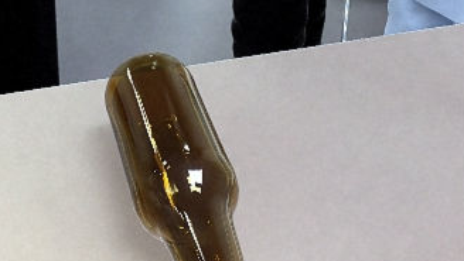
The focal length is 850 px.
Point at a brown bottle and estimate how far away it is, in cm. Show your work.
Location: (171, 134)
Edge pixels: (137, 215), (238, 188)
Span in pixels = sqrt((238 - 137)^2 + (215 - 188)^2) = 105 px
Actual span ≈ 5.1 cm
Depth = focal length * actual span / span in pixels = 850 * 5.1 / 105 = 41.3 cm
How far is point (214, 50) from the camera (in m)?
2.29
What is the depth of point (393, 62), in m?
0.58
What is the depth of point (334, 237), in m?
0.44
